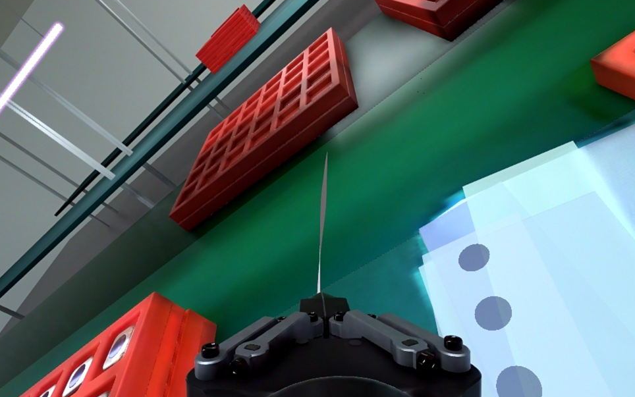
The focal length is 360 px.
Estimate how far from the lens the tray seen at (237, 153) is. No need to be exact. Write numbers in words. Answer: seventy-seven centimetres
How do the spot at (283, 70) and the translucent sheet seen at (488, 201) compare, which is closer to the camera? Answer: the translucent sheet seen at (488, 201)
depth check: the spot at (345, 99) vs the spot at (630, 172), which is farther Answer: the spot at (345, 99)
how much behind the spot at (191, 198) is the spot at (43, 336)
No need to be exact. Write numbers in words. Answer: thirty-two centimetres
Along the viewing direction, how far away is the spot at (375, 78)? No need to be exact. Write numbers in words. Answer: sixty-seven centimetres
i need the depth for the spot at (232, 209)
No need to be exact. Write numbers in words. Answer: seventy-two centimetres
